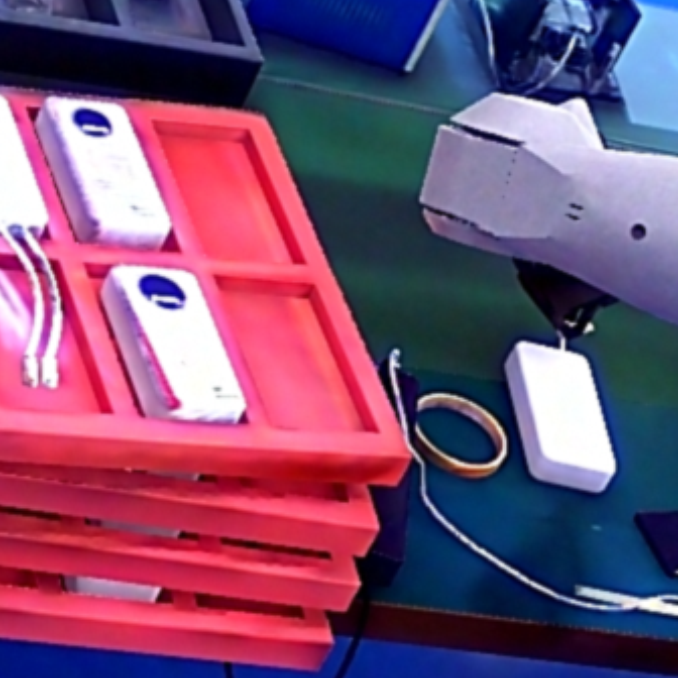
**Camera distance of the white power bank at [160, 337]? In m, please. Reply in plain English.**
The white power bank at [160, 337] appears at a camera distance of 2.35 meters.

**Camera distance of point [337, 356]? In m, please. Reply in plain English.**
Point [337, 356] appears at a camera distance of 2.45 meters.

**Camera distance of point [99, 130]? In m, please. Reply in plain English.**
Point [99, 130] appears at a camera distance of 2.51 meters.

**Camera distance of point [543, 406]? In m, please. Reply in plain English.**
Point [543, 406] appears at a camera distance of 2.74 meters.

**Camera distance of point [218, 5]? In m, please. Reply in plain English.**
Point [218, 5] appears at a camera distance of 2.99 meters.

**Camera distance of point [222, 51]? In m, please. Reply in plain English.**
Point [222, 51] appears at a camera distance of 2.91 meters.

